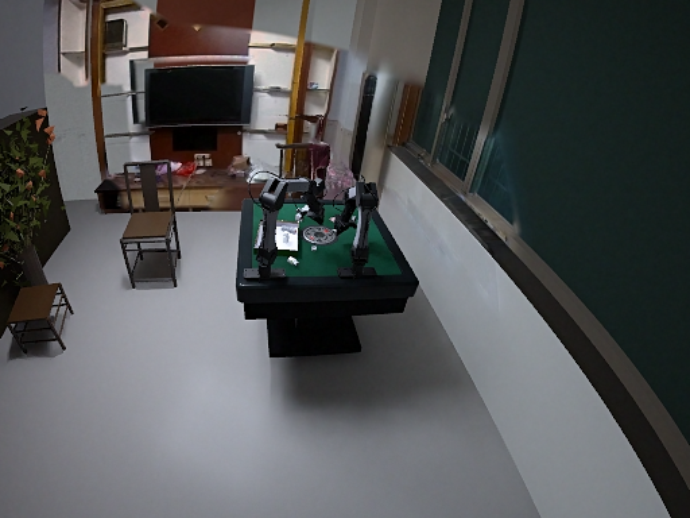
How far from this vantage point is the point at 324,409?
1.841 m

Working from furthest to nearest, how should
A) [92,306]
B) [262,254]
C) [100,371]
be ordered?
[92,306] > [100,371] > [262,254]

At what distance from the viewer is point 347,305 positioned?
1760 millimetres

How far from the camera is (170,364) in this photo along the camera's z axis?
1.881 metres

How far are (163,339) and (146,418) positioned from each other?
619 millimetres

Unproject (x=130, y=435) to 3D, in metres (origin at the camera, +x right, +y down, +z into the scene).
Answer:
(-1.193, 0.976, 1.428)

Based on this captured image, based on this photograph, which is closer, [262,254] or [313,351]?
[262,254]

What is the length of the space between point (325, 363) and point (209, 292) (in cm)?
108.8

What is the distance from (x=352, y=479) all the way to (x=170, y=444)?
0.992 meters

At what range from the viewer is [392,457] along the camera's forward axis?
1628 mm

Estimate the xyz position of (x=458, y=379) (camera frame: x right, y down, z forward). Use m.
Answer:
(0.788, 0.835, 2.141)

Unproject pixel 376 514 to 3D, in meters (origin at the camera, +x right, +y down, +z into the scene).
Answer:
(0.158, 1.277, 1.345)

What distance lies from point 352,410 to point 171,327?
136.0cm

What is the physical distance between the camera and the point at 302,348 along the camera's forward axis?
2136 millimetres

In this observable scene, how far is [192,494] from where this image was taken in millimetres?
1267

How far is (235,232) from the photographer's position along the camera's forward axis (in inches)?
127.02

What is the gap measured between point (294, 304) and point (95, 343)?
1.537 m

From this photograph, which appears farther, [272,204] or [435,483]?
[435,483]

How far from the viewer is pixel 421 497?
56.70 inches

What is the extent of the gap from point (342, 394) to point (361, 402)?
0.126 metres

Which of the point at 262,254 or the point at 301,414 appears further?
the point at 301,414

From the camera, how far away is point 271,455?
5.078ft

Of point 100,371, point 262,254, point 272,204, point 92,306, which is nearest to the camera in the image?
point 272,204
